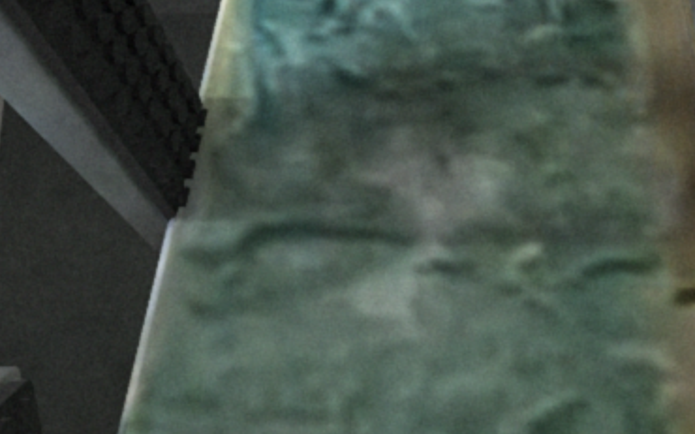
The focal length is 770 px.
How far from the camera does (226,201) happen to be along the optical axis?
4.68 inches

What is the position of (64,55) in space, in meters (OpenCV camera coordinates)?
(-0.030, -0.018, 0.089)

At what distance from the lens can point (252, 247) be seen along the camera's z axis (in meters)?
0.115

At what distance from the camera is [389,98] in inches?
4.85

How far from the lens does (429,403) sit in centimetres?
9.9

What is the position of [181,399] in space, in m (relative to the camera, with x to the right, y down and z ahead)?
(-0.021, 0.023, 0.106)

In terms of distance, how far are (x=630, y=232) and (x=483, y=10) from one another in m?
0.048

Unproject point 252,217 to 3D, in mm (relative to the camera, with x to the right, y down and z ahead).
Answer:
(-13, 0, 117)

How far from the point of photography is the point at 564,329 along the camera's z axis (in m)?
0.101

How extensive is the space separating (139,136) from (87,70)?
1.5 cm

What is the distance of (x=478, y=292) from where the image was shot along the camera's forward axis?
105mm

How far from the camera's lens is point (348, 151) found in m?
0.120

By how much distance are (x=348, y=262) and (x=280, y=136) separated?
0.082 ft

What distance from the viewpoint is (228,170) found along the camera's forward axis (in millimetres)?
122

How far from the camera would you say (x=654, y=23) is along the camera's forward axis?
0.122m

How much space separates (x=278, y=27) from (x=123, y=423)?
6.7 centimetres
